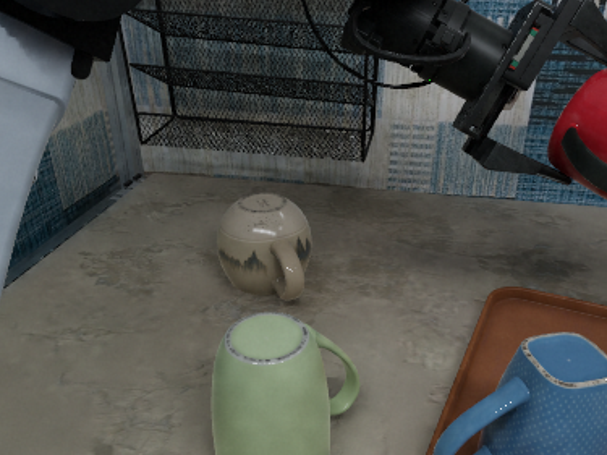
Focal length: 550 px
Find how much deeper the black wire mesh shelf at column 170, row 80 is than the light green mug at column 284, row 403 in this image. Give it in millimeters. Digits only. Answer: 484
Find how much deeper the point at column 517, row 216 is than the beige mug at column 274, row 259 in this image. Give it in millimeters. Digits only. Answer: 200
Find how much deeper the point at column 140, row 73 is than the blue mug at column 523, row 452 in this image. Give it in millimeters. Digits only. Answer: 572
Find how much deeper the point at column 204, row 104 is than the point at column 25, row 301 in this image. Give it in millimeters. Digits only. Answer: 310
